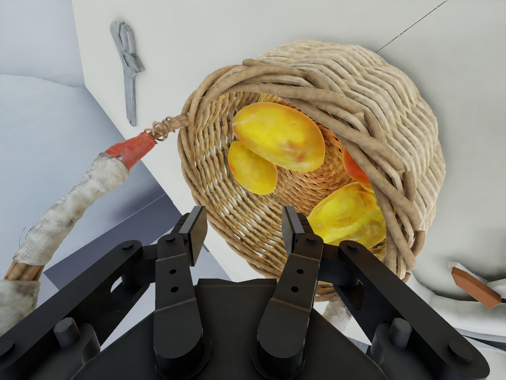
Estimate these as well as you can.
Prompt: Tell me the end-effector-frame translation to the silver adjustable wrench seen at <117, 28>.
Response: 0.201 meters to the left; 0.182 meters up; 0.268 meters forward

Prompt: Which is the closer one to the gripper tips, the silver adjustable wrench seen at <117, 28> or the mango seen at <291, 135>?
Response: the mango

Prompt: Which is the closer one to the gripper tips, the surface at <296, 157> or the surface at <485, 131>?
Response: the surface at <296, 157>

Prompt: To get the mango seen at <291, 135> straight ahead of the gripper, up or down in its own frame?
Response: up

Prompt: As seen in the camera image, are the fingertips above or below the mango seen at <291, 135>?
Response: below

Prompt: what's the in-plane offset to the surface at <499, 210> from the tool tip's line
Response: 0.186 meters to the right; 0.003 meters up

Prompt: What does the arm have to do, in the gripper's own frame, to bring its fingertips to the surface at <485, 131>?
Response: 0.158 meters to the right; 0.058 meters up; 0.013 meters forward

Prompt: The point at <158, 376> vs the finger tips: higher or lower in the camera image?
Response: lower

